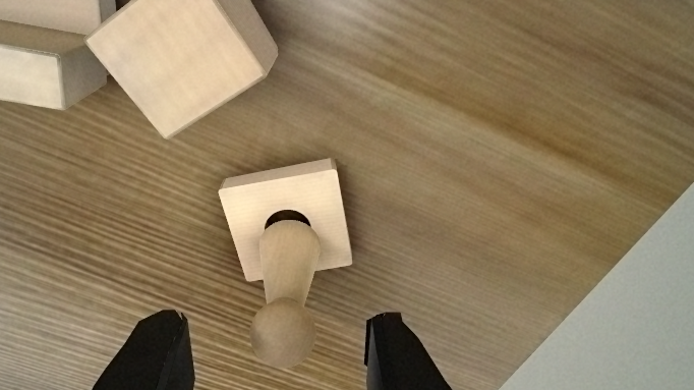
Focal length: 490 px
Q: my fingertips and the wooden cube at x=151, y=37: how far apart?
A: 90 mm
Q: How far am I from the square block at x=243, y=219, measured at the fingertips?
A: 58 mm
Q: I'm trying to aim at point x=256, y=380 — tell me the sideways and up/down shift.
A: 17 mm to the left; 88 mm down
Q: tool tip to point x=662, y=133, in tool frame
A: 139 mm to the right; 43 mm up; 63 mm forward
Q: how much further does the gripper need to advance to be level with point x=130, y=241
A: 66 mm
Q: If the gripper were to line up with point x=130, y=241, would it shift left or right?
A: left
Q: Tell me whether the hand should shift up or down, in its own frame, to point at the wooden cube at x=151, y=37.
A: up
